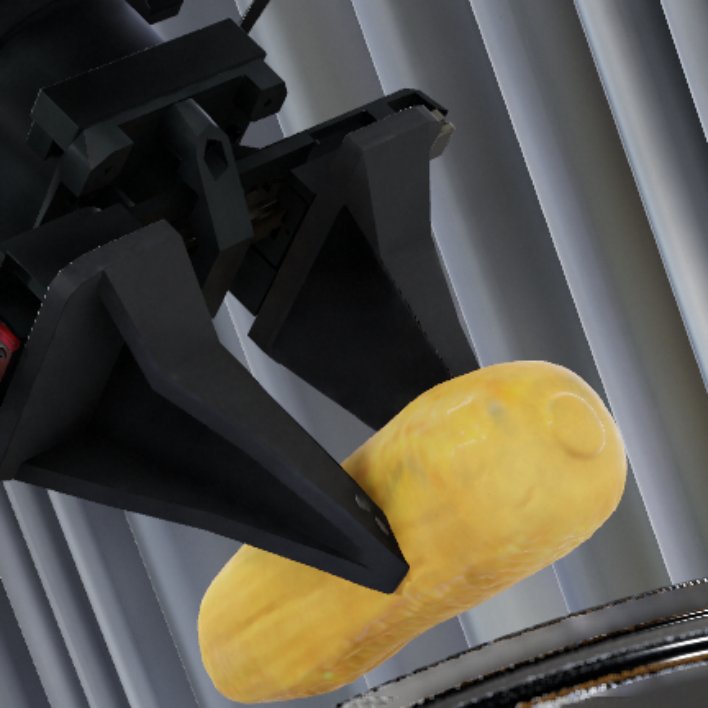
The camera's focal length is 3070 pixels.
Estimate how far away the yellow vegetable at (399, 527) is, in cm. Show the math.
True size ≈ 3.8 cm
Endpoints: (354, 451), (453, 617)
Size in pixels = √((453 - 354)² + (617 - 451)²) = 193 px
Distance = focal length × true size / size in pixels = 3070 × 3.8 / 193 = 60.4 cm
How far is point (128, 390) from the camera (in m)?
0.602
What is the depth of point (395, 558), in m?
0.584
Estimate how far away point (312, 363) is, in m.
0.644
